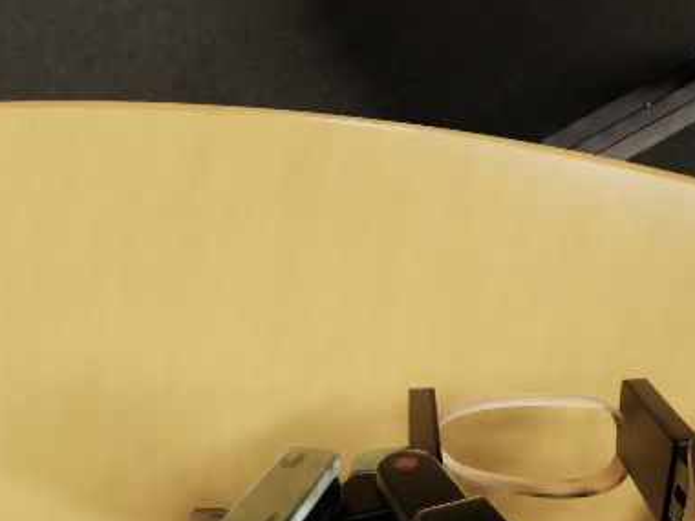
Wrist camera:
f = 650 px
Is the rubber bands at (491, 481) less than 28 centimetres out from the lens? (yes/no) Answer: yes
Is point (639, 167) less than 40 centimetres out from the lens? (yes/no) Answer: yes
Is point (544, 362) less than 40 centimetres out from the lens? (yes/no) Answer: yes
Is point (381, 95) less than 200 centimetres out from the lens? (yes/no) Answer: yes
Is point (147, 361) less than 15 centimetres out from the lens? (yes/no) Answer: no
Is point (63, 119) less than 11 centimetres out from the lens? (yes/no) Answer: no
